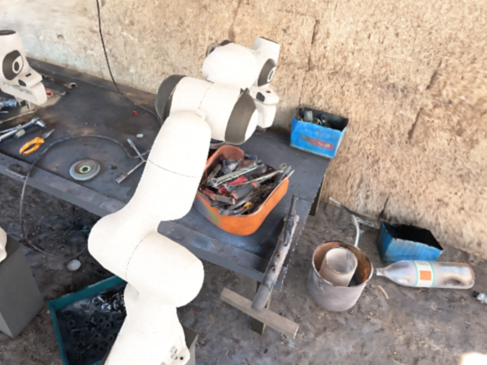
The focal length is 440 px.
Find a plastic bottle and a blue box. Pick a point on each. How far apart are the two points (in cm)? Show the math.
Plastic bottle: at (428, 279), depth ≈ 157.7 cm
Blue box: at (315, 141), depth ≈ 163.4 cm
Difference across the image ≈ 63.2 cm
Depth difference = 163.4 - 157.7 = 5.7 cm
Total distance = sqrt(difference across the image^2 + depth difference^2) = sqrt(63.2^2 + 5.7^2) = 63.5 cm
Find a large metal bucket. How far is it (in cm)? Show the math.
Pixel: (325, 295)
Edges: (318, 304), (353, 245)
Apparent span = sqrt((353 - 318)^2 + (304 - 245)^2) = 69 px
Physical span ≈ 24.4 cm
Depth = focal length * physical span / apparent span = 440 * 24.4 / 69 = 155.6 cm
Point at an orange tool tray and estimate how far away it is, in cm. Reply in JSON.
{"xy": [238, 221], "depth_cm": 131.2}
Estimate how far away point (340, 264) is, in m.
1.602
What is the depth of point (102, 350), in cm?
139.2
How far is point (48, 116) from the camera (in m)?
1.842
